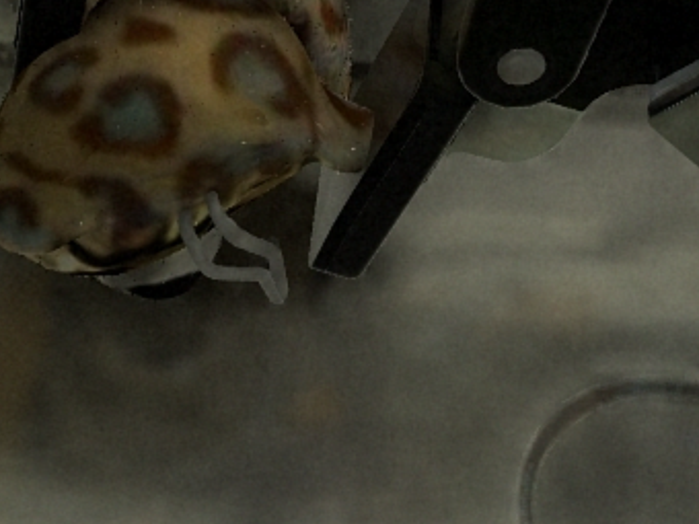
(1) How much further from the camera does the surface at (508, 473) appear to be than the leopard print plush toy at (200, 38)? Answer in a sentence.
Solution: Subtracting the depth of the leopard print plush toy at (200, 38) from that of the surface at (508, 473) gives 21 mm.
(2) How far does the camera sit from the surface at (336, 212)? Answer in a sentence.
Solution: The surface at (336, 212) has a depth from the camera of 132 mm.
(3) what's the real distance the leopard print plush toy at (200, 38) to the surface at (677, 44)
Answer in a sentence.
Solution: A straight line from the leopard print plush toy at (200, 38) to the surface at (677, 44) would be 46 mm long.
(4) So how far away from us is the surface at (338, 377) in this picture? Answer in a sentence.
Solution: The camera's distance to the surface at (338, 377) comes out to 137 mm.
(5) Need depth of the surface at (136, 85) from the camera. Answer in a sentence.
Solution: The z-distance from the camera to the surface at (136, 85) is 108 mm.
